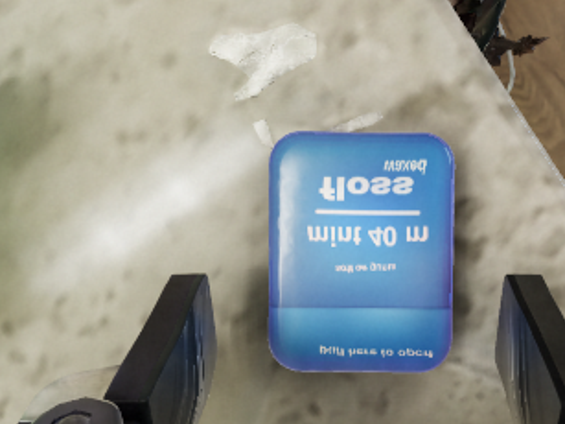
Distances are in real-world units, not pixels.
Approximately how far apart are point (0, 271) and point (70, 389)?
0.222ft

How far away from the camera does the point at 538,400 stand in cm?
8.8

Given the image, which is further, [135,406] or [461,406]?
[461,406]

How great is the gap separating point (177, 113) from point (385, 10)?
5.5cm

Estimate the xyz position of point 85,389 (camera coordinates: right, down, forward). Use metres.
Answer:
(-0.029, 0.027, 0.094)

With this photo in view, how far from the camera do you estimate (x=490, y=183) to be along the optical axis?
0.135 meters

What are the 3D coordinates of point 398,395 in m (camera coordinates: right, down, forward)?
(0.028, 0.044, 0.138)

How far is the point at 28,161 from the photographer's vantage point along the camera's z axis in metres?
0.150

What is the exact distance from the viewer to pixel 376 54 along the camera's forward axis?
13.9 cm

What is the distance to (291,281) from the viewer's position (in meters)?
0.123

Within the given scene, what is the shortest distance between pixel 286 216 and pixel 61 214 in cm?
5.9

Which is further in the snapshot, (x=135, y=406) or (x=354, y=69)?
(x=354, y=69)

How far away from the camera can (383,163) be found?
0.121 metres

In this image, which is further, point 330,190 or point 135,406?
point 330,190

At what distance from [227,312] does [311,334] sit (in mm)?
28

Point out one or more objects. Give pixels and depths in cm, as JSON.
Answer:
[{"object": "white scrap", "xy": [286, 41], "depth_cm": 13.8}, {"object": "blue floss case", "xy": [374, 198], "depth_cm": 12.1}]

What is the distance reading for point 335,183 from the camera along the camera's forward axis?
4.82 inches

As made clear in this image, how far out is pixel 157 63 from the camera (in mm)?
146
